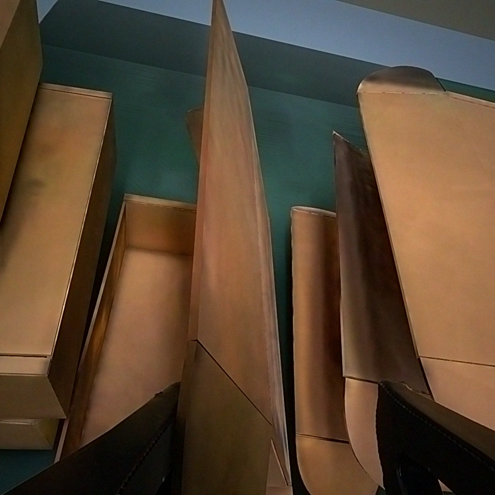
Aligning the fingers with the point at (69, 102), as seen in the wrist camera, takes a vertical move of 0.07 m up.
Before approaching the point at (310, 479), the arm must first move 0.03 m to the right and 0.13 m down.
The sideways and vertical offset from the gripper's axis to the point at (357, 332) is 0.04 m to the right and 0.04 m down.
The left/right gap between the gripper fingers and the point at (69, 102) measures 0.12 m to the left.
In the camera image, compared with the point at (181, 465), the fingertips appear higher.
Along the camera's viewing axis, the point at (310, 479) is 0.22 m out.
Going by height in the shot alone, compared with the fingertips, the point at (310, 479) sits lower.
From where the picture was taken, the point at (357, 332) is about 0.19 m away.
